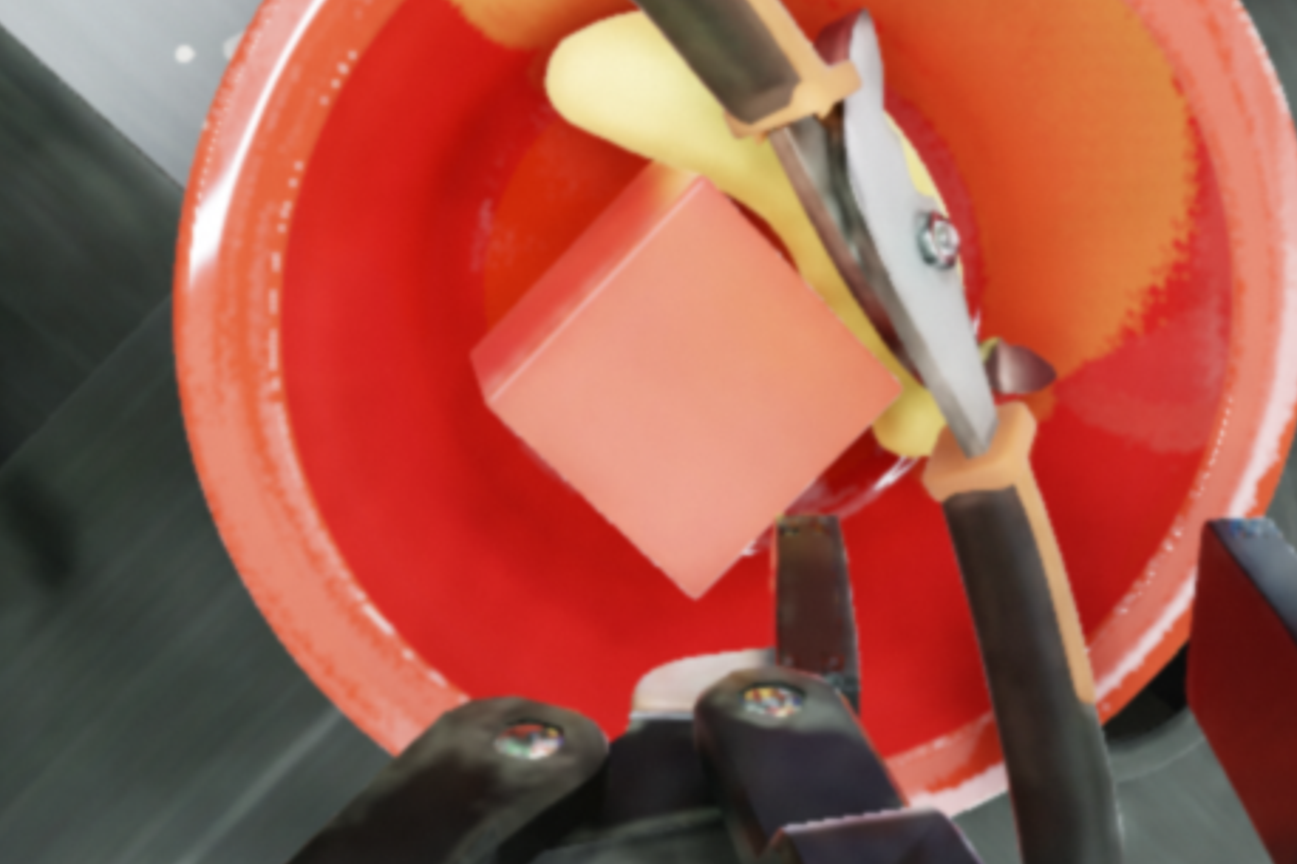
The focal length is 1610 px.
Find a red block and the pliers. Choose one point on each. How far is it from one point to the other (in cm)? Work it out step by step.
Red block: at (675, 318), depth ≈ 24.1 cm
Pliers: at (1023, 681), depth ≈ 25.3 cm
Difference across the image ≈ 7.9 cm
Depth difference = 25.3 − 24.1 = 1.2 cm
Distance = √(difference across the image² + depth difference²) = √(7.9² + 1.2²) = 8.0 cm
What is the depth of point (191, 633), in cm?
102.4
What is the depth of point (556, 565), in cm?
28.4
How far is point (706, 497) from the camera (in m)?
0.25
